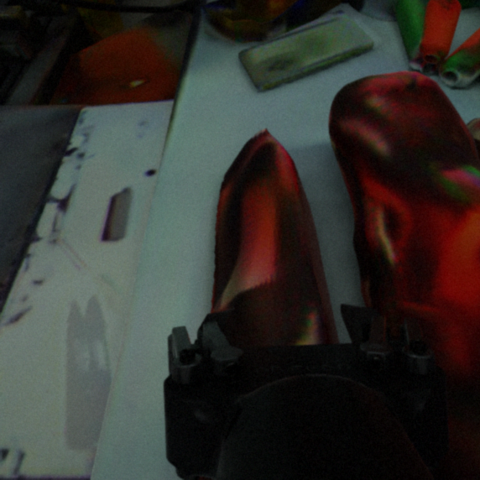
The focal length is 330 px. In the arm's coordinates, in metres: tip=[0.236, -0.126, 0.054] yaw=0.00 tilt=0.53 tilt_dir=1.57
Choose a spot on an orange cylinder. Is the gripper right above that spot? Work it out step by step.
Orange cylinder: pixel (444, 23)
Where the gripper would land: (284, 331)
Gap right in the picture ≈ 0.223 m
Gap up in the picture ≈ 0.356 m
Picture right, in the arm's axes = (cos(yaw), sin(yaw)) = (cos(0.00), sin(0.00)) = (1.000, 0.000)
Picture up, in the arm's axes = (-sin(yaw), cos(yaw)) = (0.000, 1.000)
Move = gap right * picture right + gap up * picture up = 0.223 * (1.000, 0.000) + 0.356 * (0.000, 1.000) = (0.223, 0.356) m
Target = tip + move = (0.236, -0.126) + (0.223, 0.356) = (0.459, 0.230) m
Length of the move = sqrt(0.223^2 + 0.356^2) = 0.420 m
Lined up (within 0.02 m)? 0.420 >= 0.02, so no
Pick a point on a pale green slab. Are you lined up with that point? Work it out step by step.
Pale green slab: pixel (324, 45)
Where the gripper would land: (284, 331)
Gap right in the picture ≈ 0.081 m
Gap up in the picture ≈ 0.392 m
Picture right, in the arm's axes = (cos(yaw), sin(yaw)) = (cos(0.00), sin(0.00)) = (1.000, 0.000)
Picture up, in the arm's axes = (-sin(yaw), cos(yaw)) = (0.000, 1.000)
Move = gap right * picture right + gap up * picture up = 0.081 * (1.000, 0.000) + 0.392 * (0.000, 1.000) = (0.081, 0.392) m
Target = tip + move = (0.236, -0.126) + (0.081, 0.392) = (0.317, 0.266) m
Length of the move = sqrt(0.081^2 + 0.392^2) = 0.400 m
Lined up (within 0.02 m)? 0.400 >= 0.02, so no
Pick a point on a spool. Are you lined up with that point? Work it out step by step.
Spool: pixel (468, 66)
Where the gripper would land: (284, 331)
Gap right in the picture ≈ 0.251 m
Gap up in the picture ≈ 0.306 m
Picture right, in the arm's axes = (cos(yaw), sin(yaw)) = (cos(0.00), sin(0.00)) = (1.000, 0.000)
Picture up, in the arm's axes = (-sin(yaw), cos(yaw)) = (0.000, 1.000)
Move = gap right * picture right + gap up * picture up = 0.251 * (1.000, 0.000) + 0.306 * (0.000, 1.000) = (0.251, 0.306) m
Target = tip + move = (0.236, -0.126) + (0.251, 0.306) = (0.487, 0.180) m
Length of the move = sqrt(0.251^2 + 0.306^2) = 0.396 m
Lined up (within 0.02 m)? 0.396 >= 0.02, so no
